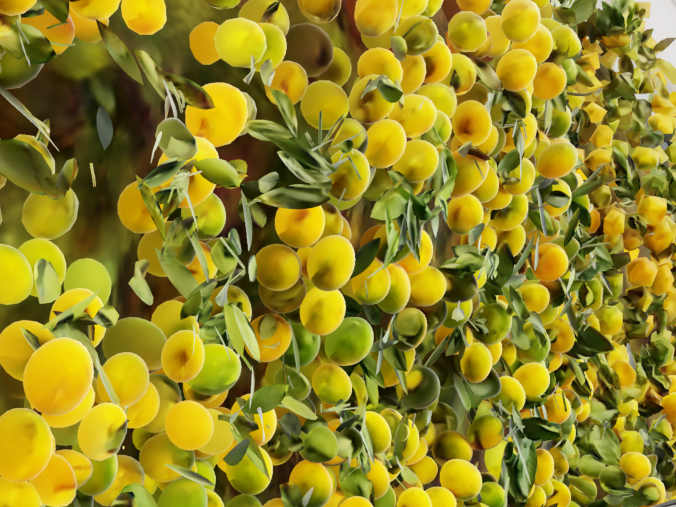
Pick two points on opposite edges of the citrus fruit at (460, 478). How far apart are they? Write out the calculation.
Physical span: about 6.3 cm
Edges: (444, 463), (477, 494)
Span in the image = sqrt((477 - 444)^2 + (494 - 463)^2) = 45 px
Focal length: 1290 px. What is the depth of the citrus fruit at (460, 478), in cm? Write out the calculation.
Depth = focal length * physical span / span in the image = 1290 * 6.3 / 45 = 180.6 cm
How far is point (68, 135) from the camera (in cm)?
131.4
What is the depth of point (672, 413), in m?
2.66
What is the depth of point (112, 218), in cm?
137.2
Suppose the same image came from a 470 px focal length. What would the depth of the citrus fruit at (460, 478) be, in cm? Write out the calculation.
Depth = focal length * physical span / span in the image = 470 * 6.3 / 45 = 65.8 cm
